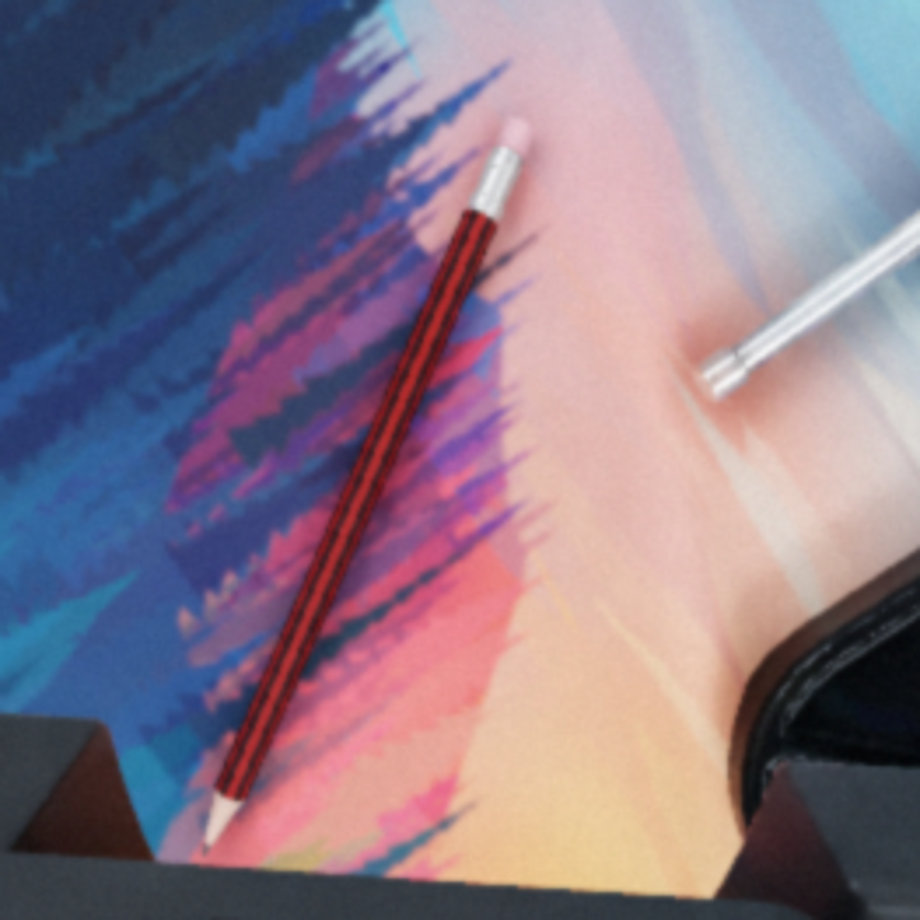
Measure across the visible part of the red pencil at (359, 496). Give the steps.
Actual size ≈ 18.8 cm
Endpoints: (204, 856), (523, 119)
Size in the image = √((523 − 204)² + (856 − 119)²) = 803 px
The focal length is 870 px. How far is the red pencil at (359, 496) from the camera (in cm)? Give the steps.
Distance from the camera = focal length × actual size / size in the image = 870 × 18.8 / 803 = 20.4 cm
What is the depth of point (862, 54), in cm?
19.5
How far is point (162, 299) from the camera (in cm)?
20.7
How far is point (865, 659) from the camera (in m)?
0.19
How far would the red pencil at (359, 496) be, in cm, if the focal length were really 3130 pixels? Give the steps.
Distance from the camera = focal length × actual size / size in the image = 3130 × 18.8 / 803 = 73.3 cm
